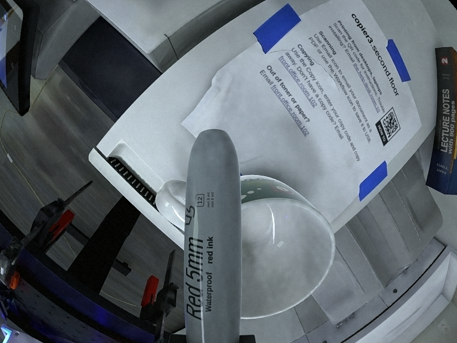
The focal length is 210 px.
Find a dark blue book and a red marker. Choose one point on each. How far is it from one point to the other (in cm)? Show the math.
Dark blue book: pixel (451, 173), depth ≈ 18.0 cm
Red marker: pixel (205, 302), depth ≈ 6.4 cm
Offset in the image plane ≈ 37.7 cm
Depth offset = 18.0 − 6.4 = 11.6 cm
Straight-line distance = √(offset in the image plane² + depth offset²) = √(37.7² + 11.6²) = 39.4 cm
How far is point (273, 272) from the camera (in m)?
0.214
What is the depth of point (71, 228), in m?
1.212
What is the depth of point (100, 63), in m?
0.276
